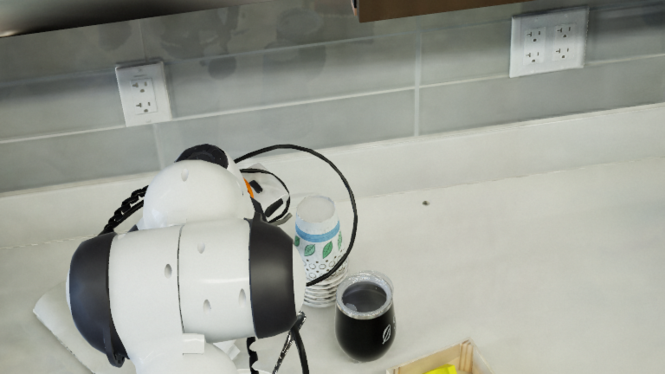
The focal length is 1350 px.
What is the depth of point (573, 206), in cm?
217.2
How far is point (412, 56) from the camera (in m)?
2.04
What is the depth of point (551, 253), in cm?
209.9
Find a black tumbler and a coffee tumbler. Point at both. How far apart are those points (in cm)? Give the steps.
Black tumbler: pixel (366, 330), depth ≈ 188.6 cm
Coffee tumbler: pixel (363, 286), depth ≈ 191.7 cm
Offset across the image ≈ 5.9 cm
Depth offset = 191.7 − 188.6 = 3.1 cm
Total distance = √(offset across the image² + depth offset²) = √(5.9² + 3.1²) = 6.7 cm
